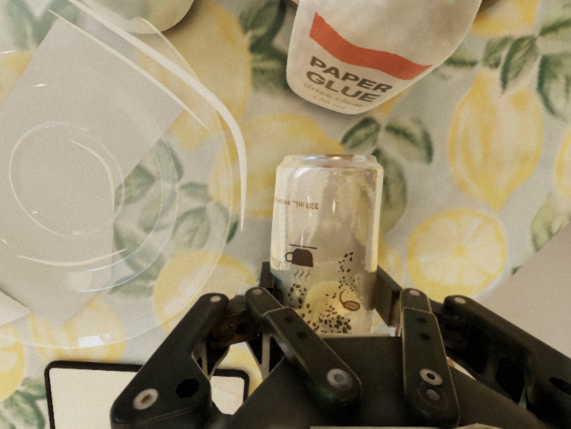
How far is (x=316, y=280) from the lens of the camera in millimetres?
122

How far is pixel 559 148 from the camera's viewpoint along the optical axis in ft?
0.554

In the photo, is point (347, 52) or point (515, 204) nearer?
point (347, 52)

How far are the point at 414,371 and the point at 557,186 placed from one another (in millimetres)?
203

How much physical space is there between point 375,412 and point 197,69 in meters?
0.182

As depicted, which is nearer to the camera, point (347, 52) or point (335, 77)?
point (347, 52)

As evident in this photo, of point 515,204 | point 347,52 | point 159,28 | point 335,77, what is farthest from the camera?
point 515,204

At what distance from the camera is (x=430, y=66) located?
3.21 inches

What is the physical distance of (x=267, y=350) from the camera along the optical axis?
0.301 feet

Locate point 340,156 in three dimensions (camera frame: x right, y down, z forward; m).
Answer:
(0.025, -0.026, 0.109)

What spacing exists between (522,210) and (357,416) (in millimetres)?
201

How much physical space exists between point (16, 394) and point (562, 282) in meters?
1.670

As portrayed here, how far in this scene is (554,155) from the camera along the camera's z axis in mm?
170

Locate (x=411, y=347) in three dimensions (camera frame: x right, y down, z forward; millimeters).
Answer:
(40, 42, 77)

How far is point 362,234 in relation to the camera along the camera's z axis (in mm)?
118

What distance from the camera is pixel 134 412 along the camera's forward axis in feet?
0.191

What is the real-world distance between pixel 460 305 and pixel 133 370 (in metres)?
0.222

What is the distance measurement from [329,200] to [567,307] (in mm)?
1632

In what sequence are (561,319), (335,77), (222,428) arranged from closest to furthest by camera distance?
(222,428), (335,77), (561,319)

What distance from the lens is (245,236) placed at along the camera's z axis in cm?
17.2

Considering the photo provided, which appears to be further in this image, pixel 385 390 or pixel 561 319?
pixel 561 319

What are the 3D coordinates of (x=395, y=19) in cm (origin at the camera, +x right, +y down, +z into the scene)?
(2.9, -5.1, 6.3)

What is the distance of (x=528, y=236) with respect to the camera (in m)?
0.182
